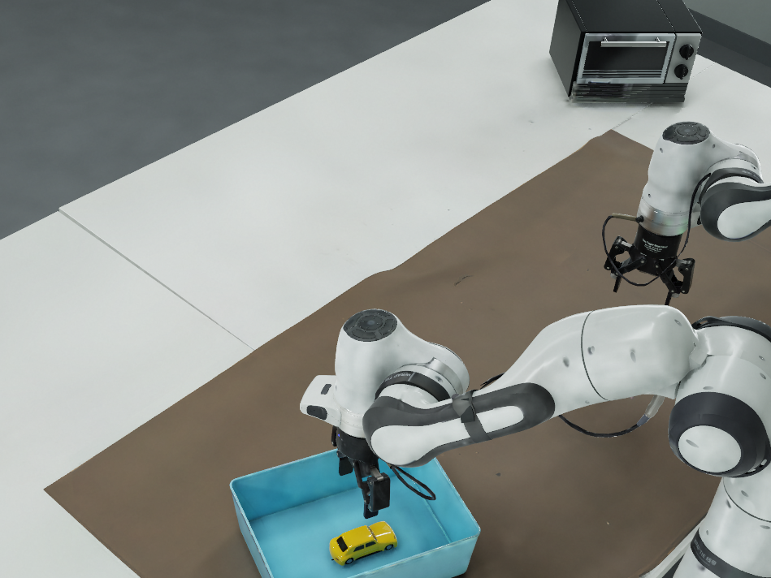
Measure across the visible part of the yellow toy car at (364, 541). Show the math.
True size ~ 10.5 cm
Opposite edges: (330, 553), (393, 531)
Size in the image = sqrt((393 - 330)**2 + (553 - 531)**2) = 67 px
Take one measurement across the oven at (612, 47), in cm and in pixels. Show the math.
True size ~ 36.7 cm
Opposite edges: (550, 47), (698, 47)
Size in the image = 698 - 550 = 148 px
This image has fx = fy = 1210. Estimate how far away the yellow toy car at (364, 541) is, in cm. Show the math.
Distance from the camera = focal length * true size / size in the image = 1210 * 10.5 / 67 = 189.6 cm
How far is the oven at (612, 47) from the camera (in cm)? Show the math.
Distance from the camera = focal length * true size / size in the image = 1210 * 36.7 / 148 = 300.0 cm
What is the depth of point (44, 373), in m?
2.154
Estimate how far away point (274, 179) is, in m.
2.610
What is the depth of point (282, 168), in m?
2.643
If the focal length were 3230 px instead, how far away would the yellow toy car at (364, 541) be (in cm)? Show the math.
Distance from the camera = focal length * true size / size in the image = 3230 * 10.5 / 67 = 506.2 cm
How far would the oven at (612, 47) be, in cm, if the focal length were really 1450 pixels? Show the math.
Distance from the camera = focal length * true size / size in the image = 1450 * 36.7 / 148 = 359.6 cm
